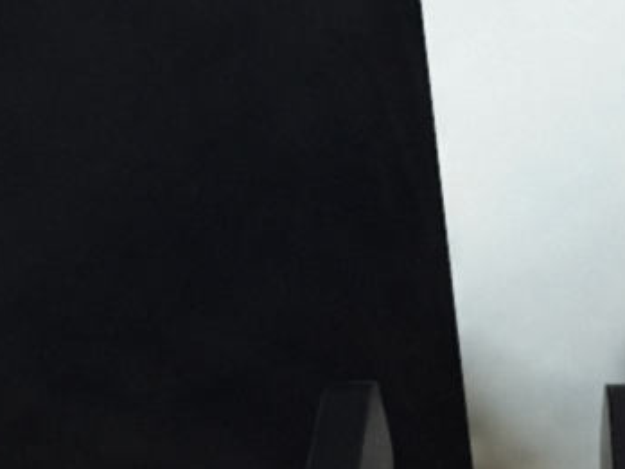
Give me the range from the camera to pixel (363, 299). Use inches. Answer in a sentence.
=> From the viewpoint of this photo, pixel (363, 299) is 5.2 in away.
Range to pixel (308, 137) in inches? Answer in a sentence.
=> Measured from the camera, pixel (308, 137) is 4.3 in away.
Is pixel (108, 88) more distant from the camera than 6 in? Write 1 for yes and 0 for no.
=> 0
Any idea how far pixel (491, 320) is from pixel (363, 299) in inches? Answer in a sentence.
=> Measured in 3D, the distance from pixel (491, 320) to pixel (363, 299) is 0.8 in.
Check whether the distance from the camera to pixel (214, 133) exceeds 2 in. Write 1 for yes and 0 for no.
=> 1
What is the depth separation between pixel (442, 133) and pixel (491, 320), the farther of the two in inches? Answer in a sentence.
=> The extra depth of pixel (491, 320) over pixel (442, 133) is 1.0 in.
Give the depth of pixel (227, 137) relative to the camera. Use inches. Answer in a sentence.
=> The distance from the camera to pixel (227, 137) is 4.4 in.
